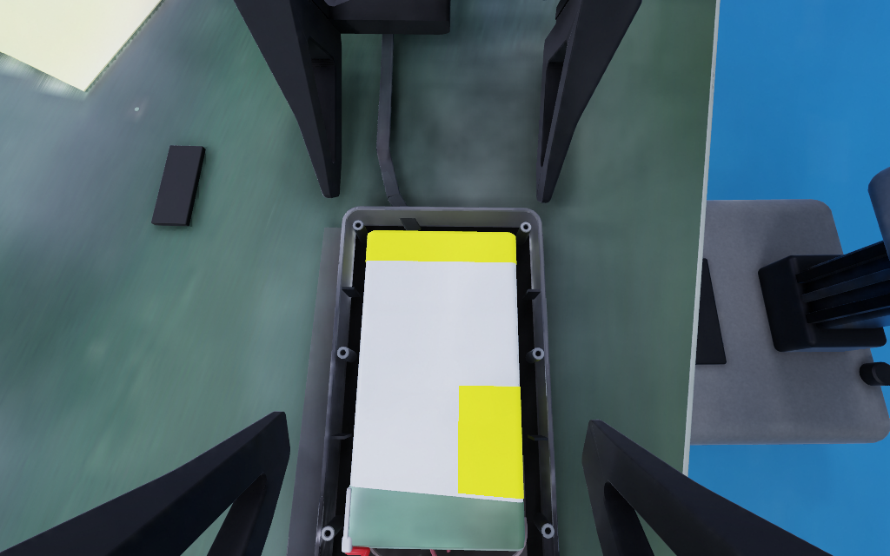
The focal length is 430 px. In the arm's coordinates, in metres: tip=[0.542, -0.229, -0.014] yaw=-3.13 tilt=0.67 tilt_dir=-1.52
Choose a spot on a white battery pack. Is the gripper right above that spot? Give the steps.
White battery pack: pixel (461, 371)
Spot straight below the gripper: (439, 427)
Error right in the image ≈ 0.007 m
Error up in the image ≈ 0.018 m
Image right, in the arm's axes = (cos(yaw), sin(yaw)) = (cos(-3.13), sin(-3.13)) = (-1.000, -0.012)
Image up, in the arm's axes = (-sin(yaw), cos(yaw)) = (0.012, -1.000)
Move = error right × image right + error up × image up = 0.007 × (-1.000, -0.012) + 0.018 × (0.012, -1.000) = (-0.007, -0.018) m
New position = tip + move = (0.542, -0.229) + (-0.007, -0.018) = (0.535, -0.247) m
Distance to move = √((-0.007)² + (-0.018)²) = 0.019 m
Lined up (within 0.02 m)? 0.019 < 0.02, so yes
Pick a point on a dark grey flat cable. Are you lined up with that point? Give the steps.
Dark grey flat cable: pixel (395, 201)
Spot straight below the gripper: (439, 427)
Error right in the image ≈ -0.022 m
Error up in the image ≈ 0.089 m
Image right, in the arm's axes = (cos(yaw), sin(yaw)) = (cos(-3.13), sin(-3.13)) = (-1.000, -0.012)
Image up, in the arm's axes = (-sin(yaw), cos(yaw)) = (0.012, -1.000)
Move = error right × image right + error up × image up = -0.022 × (-1.000, -0.012) + 0.089 × (0.012, -1.000) = (0.023, -0.089) m
New position = tip + move = (0.542, -0.229) + (0.023, -0.089) = (0.565, -0.318) m
Distance to move = √(0.023² + (-0.089)²) = 0.092 m
Lined up (within 0.02 m)? 0.092 ≥ 0.02, so no
